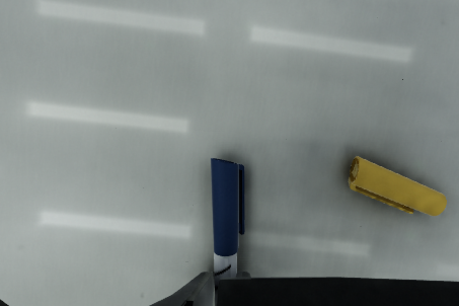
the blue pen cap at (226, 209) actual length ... 4 centimetres
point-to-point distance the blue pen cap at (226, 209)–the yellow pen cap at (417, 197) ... 8 centimetres
